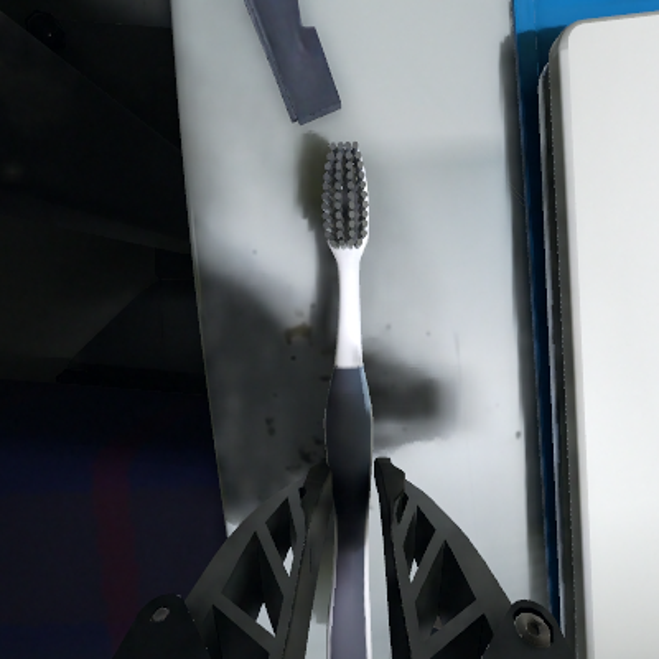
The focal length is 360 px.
The remaining forward travel before the fingers are even with the dark grey notched bar at 310,71 is 50 mm.
Measured against the claw, the dark grey notched bar at 310,71 lies left.
